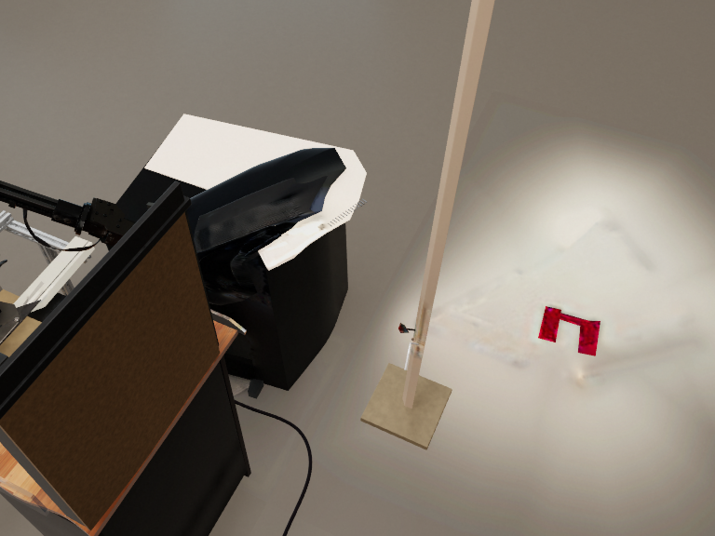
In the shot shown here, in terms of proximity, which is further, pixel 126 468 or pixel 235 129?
pixel 235 129

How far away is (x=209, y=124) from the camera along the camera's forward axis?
1.611 metres

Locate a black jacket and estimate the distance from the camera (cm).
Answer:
(290,192), 142.1 cm

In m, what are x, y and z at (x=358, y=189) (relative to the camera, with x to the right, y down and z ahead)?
(0.002, -0.178, 1.475)

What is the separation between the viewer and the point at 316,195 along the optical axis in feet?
4.718

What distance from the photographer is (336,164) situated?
1509mm

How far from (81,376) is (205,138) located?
0.917 m

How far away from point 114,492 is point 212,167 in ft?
2.595

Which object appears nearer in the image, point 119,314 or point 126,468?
point 119,314

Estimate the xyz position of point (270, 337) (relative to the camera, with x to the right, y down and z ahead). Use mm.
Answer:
(-205, 162, 1520)

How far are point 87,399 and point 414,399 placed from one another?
1.009 meters

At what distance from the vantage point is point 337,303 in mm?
1807

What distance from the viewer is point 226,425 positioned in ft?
4.232

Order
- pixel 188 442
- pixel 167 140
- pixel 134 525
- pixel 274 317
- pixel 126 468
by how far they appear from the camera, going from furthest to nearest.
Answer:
pixel 167 140
pixel 274 317
pixel 188 442
pixel 134 525
pixel 126 468

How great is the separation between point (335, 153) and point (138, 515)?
34.89 inches

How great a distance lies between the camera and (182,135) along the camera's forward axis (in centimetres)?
158.0

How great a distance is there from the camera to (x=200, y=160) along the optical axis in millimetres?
1523

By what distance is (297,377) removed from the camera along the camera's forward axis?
1712 millimetres
